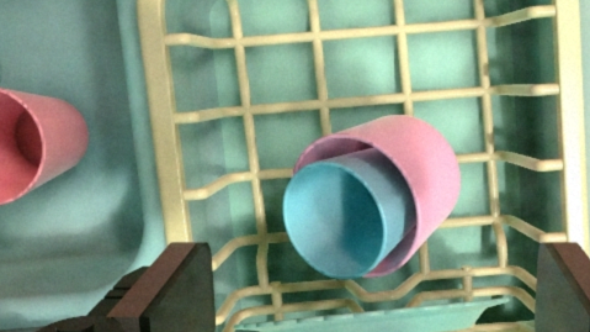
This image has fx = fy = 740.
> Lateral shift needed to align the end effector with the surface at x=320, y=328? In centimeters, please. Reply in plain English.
In the left-right direction, the surface at x=320, y=328 is displaced from the claw by 1.7 centimeters left.
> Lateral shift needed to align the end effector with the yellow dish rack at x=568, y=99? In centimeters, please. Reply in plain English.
In the left-right direction, the yellow dish rack at x=568, y=99 is displaced from the claw by 6.1 centimeters right.
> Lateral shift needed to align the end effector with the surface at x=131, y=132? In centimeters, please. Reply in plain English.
In the left-right direction, the surface at x=131, y=132 is displaced from the claw by 10.3 centimeters left.
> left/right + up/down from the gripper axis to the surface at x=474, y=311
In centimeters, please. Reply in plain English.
To line the gripper up with the surface at x=474, y=311 in its own frame, it should move 3.0 centimeters right and 3.9 centimeters down.
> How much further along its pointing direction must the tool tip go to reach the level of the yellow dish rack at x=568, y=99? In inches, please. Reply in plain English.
Counting only the direction the gripper points, the yellow dish rack at x=568, y=99 is ahead of the jaw tips by 3.9 inches.
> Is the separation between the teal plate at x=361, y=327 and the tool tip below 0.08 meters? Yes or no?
yes
